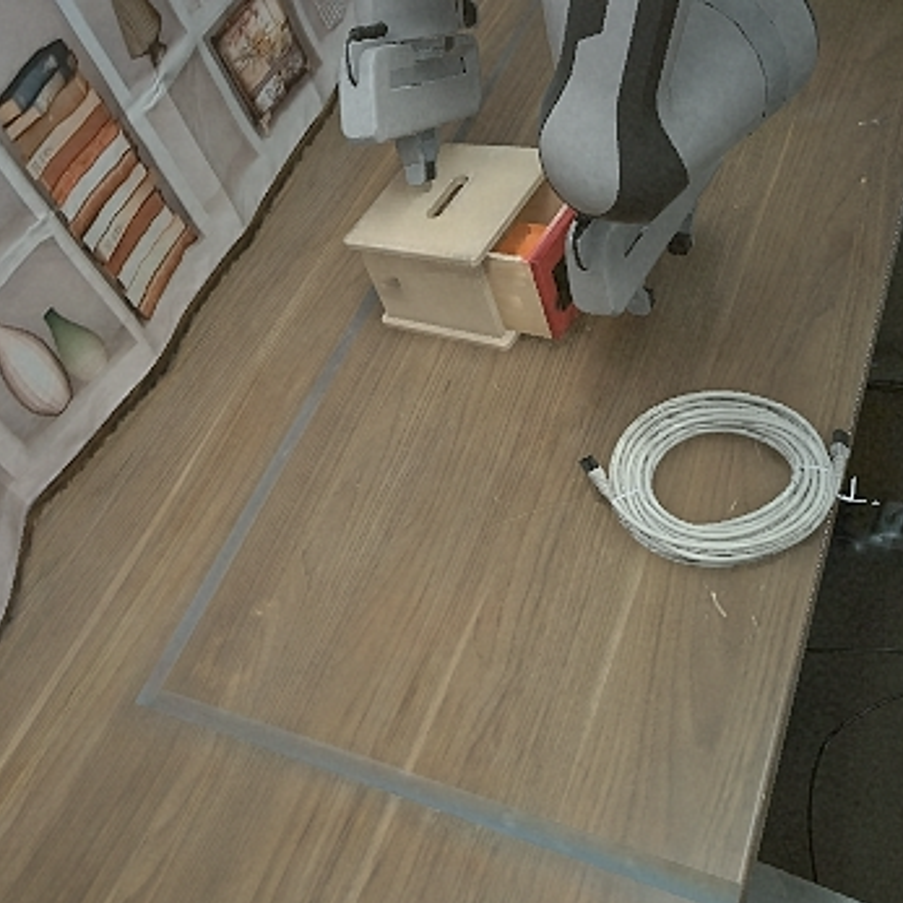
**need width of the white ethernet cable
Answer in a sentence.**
I'd estimate 15.0 cm.

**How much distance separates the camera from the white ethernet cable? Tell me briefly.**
Somewhere near 70.0 cm.

